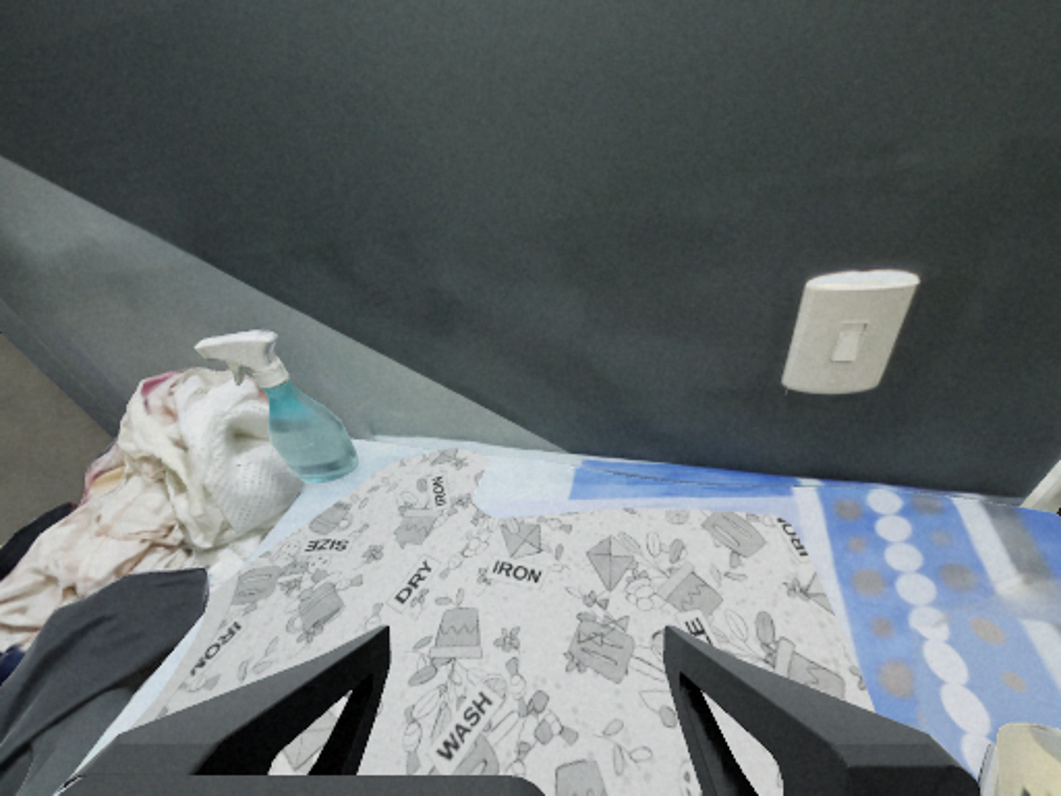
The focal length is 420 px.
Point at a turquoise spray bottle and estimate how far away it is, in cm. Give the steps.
Pixel: (324, 457)
Edges: (274, 390), (340, 478)
Size in pixels = √((340 - 274)² + (478 - 390)²) = 110 px
Real size ≈ 14.6 cm
Depth = focal length × real size / size in pixels = 420 × 14.6 / 110 = 55.7 cm
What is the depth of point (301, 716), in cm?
8.8
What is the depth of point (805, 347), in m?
0.39
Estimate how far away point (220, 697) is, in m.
0.08
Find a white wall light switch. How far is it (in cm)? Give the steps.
Pixel: (838, 314)
Edges: (804, 326), (891, 350)
Size in pixels = √((891 - 804)² + (350 - 326)²) = 90 px
Real size ≈ 7.5 cm
Depth = focal length × real size / size in pixels = 420 × 7.5 / 90 = 35.0 cm
